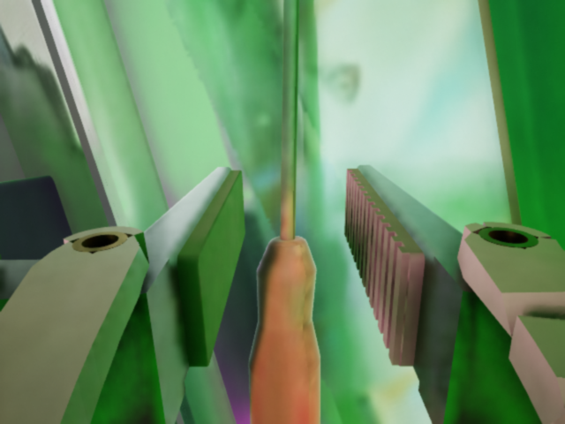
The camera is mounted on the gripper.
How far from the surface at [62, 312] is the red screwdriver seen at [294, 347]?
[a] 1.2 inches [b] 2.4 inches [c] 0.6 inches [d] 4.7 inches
d
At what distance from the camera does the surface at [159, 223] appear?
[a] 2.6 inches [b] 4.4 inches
a
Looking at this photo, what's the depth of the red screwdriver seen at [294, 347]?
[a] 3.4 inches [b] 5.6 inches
b
